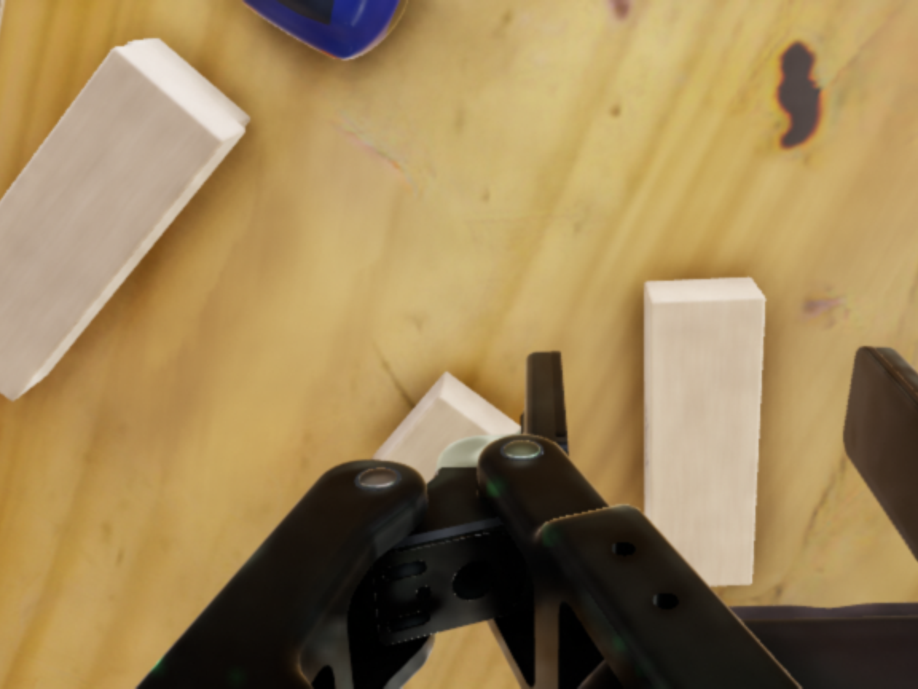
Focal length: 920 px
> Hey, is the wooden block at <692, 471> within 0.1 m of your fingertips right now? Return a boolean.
true
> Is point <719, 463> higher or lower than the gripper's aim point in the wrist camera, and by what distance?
0.035 m down
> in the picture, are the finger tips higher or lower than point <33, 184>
lower
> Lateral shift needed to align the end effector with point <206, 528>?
0.117 m left
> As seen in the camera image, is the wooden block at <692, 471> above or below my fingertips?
below
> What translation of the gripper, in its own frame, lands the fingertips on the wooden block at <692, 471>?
0.006 m right, 0.037 m down, 0.033 m forward
